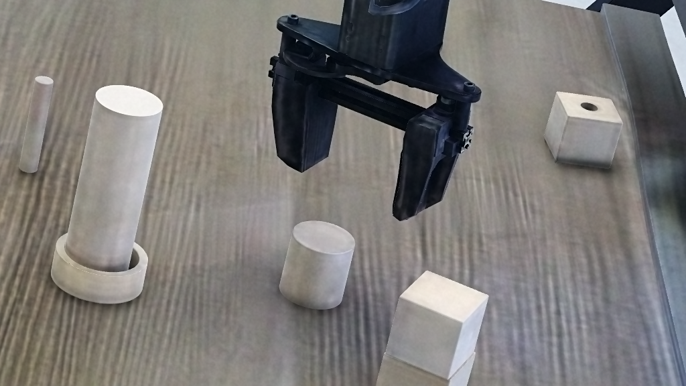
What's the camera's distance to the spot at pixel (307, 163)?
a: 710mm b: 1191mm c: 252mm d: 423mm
b
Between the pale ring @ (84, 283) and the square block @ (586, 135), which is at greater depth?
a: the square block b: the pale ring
a
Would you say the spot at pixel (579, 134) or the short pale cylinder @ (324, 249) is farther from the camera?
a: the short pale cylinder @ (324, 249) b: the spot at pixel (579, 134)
b
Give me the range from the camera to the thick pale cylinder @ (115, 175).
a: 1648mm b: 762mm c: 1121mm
c
